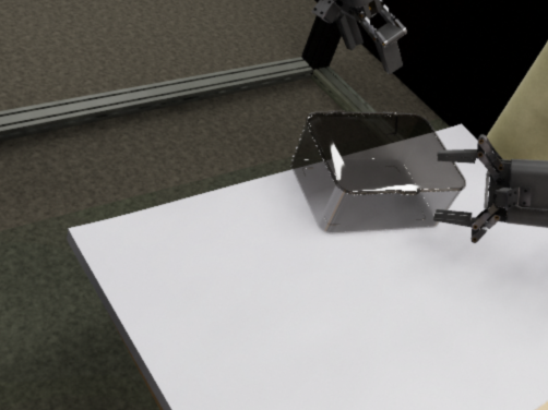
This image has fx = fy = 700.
Need the camera-distance difference: point [253, 121] minus point [81, 179].
About 0.38m
How far are point [336, 107] and point [56, 159] from each other?
About 1.02m
Give me the depth of point [342, 363].
About 0.90m
In three-dimensional space, how far apart are point [81, 179] and point [509, 68]?
About 1.45m
